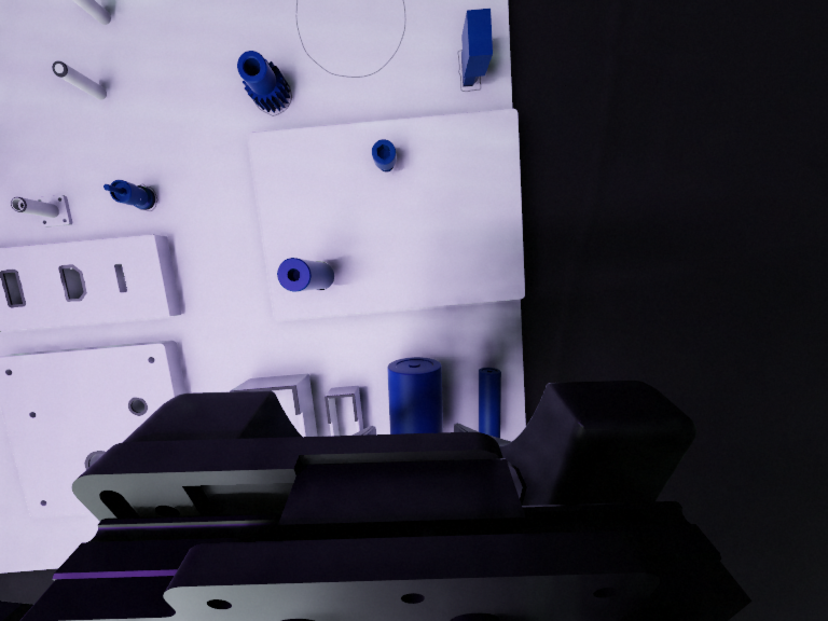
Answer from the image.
teleop check: sideways distance from claw to the thin blue rod at (485,374), in centimetres?
4.4 right
Is the tool tip closer to the blue upright peg at (298,272) or the small blue stepped cylinder at (133,193)?
blue upright peg
What does the arm have to do, in the gripper's frame, to bring its fingertips to the small blue cylinder at (384,149), in centimetres?
1.5 left, 14.1 up, 5.9 forward
Which one is the hand closer to, the surface at (102,426) or the surface at (37,196)?
surface at (102,426)
In which direction and by how much should the end effector translate sideways to align with the surface at (519,293), in centimetres?
6.2 right
